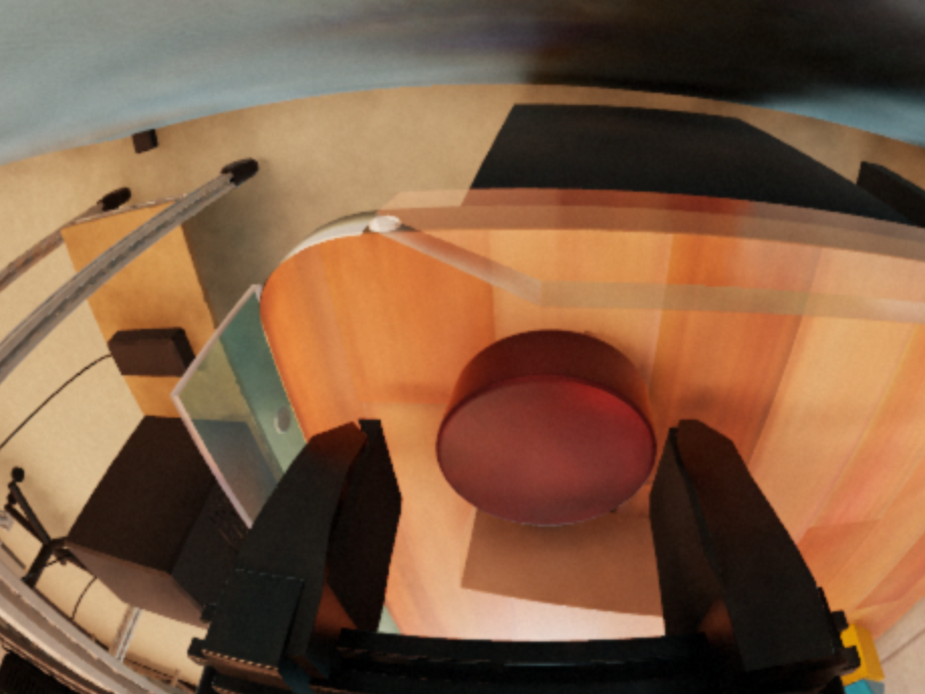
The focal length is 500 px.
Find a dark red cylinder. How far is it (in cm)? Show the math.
Location: (512, 450)
Edge pixels: (439, 426), (654, 426)
Apparent size = 654 - 439 = 215 px
Real size ~ 3.7 cm
Distance from the camera = focal length * real size / apparent size = 500 * 3.7 / 215 = 8.6 cm
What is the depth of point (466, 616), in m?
0.168
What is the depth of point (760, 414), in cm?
10.4
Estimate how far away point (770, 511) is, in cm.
6.8
